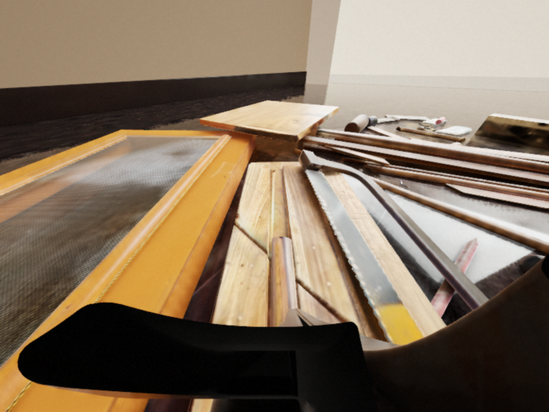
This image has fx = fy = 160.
Work out where to send the fingers, relative to themselves, to reach the long wooden strip @ 422,148. Use a full sentence.
Answer: The three-part move needed to put the fingertips on the long wooden strip @ 422,148 is 28.6 cm right, 11.0 cm up and 26.7 cm forward.
I'd like to know the vertical offset, gripper frame, from my fingers' line to the wooden slab @ 249,121. Use a full sentence.
Answer: The up/down offset of the wooden slab @ 249,121 from the tool axis, in the gripper's frame, is 17.7 cm up.
What forward advance puts the fingertips level with the long wooden rod @ 532,242? Use a full sentence.
Answer: The along-axis distance from the fingertips to the long wooden rod @ 532,242 works out to 9.1 cm.
Find the offset of the grey hacksaw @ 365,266 from the fingertip point, expressed in the gripper frame. Use a full sentence.
Answer: For the tool tip to get to the grey hacksaw, move it 5.9 cm right, 1.0 cm up and 3.1 cm forward.
sideways move needed to align with pixel 335,177? Use a full sentence.
Answer: The off-center distance of pixel 335,177 from the gripper centerline is 8.0 cm right.
